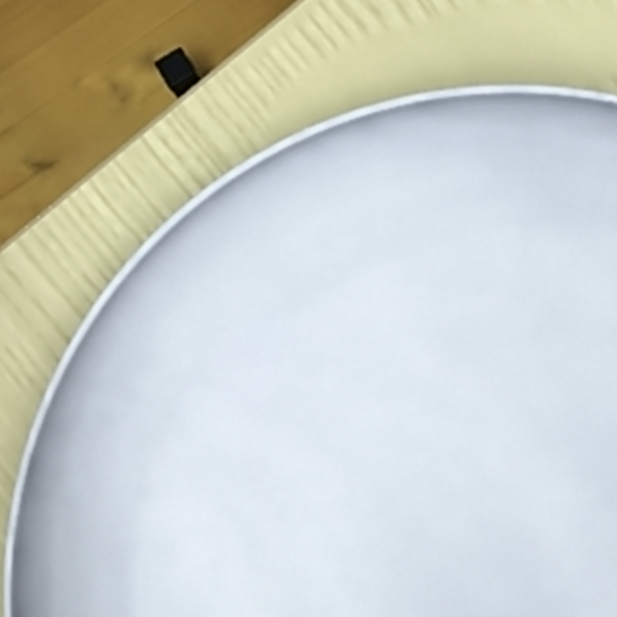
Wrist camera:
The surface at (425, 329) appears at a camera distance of 25.1 cm.
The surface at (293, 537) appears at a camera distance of 24.9 cm.
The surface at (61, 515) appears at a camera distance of 25.8 cm.
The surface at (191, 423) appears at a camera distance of 26.1 cm.
